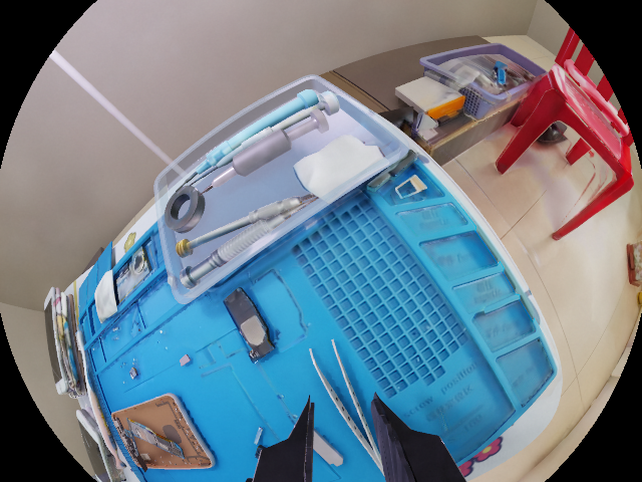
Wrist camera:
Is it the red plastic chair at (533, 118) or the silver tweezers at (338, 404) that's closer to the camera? silver tweezers
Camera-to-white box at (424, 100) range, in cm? 42.8
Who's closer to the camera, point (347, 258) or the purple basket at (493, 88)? point (347, 258)
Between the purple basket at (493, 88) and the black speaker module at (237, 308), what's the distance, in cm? 70.0
